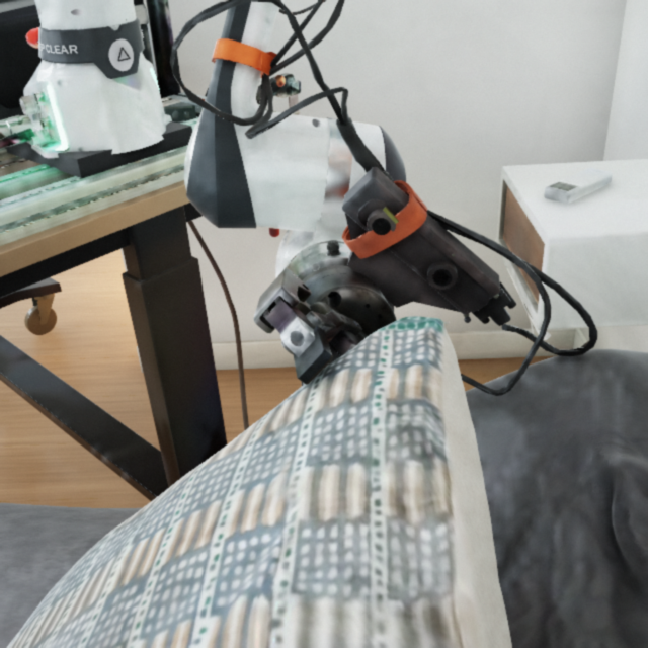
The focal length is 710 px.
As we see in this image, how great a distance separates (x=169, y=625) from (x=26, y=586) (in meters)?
0.436

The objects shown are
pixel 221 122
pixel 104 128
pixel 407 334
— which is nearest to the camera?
pixel 407 334

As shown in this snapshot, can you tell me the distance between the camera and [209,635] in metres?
0.291

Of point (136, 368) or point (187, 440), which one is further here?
point (136, 368)

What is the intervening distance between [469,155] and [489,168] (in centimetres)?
5.7

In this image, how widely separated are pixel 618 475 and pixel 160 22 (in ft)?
3.316

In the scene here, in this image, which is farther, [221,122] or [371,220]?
[221,122]

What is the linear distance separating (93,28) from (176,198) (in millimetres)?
217

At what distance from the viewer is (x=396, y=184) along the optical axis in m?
0.519

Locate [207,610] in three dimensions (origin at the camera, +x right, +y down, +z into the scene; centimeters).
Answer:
(-5.0, 12.1, 30.1)

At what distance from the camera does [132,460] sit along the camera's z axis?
1339 millimetres

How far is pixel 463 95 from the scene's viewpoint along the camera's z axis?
1519mm

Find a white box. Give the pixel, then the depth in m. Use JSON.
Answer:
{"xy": [564, 194], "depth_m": 1.031}

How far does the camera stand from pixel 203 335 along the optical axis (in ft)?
3.447

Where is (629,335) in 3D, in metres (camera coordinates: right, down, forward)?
(0.637, 0.024, 1.483)

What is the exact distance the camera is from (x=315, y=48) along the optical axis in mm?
1474

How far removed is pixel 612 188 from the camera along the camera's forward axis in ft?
3.547

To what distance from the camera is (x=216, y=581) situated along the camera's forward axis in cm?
31.0
